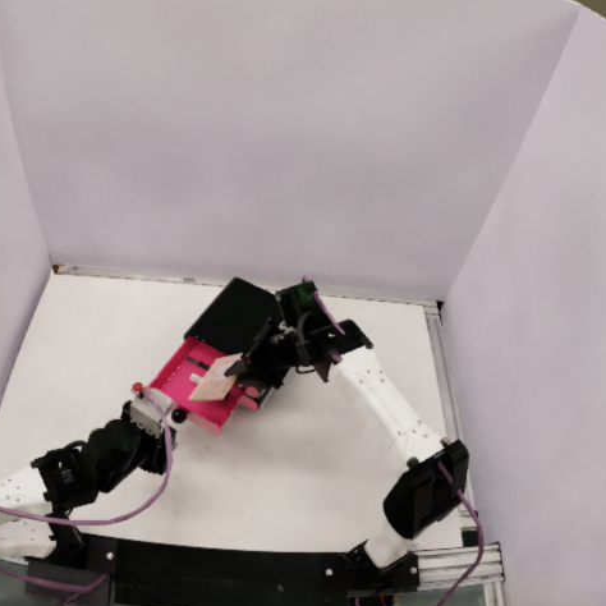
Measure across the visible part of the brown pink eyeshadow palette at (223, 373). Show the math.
Physical size ≈ 10.9 cm
Opposite edges: (203, 401), (237, 354)
Apparent size = √((237 - 203)² + (401 - 354)²) = 58 px
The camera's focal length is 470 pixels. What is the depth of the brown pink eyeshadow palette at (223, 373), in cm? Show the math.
Depth = focal length × physical size / apparent size = 470 × 10.9 / 58 = 88.3 cm
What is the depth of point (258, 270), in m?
1.277
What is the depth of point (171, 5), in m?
0.701
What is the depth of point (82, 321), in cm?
111.0
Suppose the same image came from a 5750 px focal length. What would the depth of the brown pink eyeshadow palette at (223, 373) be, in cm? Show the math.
Depth = focal length × physical size / apparent size = 5750 × 10.9 / 58 = 1080.6 cm
